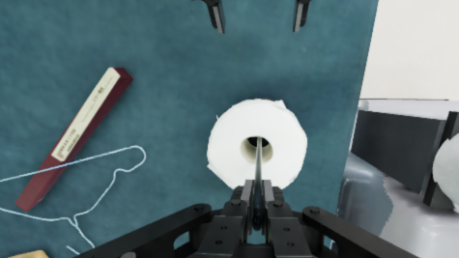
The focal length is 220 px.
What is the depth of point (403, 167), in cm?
46.5
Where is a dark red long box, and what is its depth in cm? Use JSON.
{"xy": [113, 80], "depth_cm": 34.4}
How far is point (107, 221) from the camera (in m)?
0.445
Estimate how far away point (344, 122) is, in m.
0.381
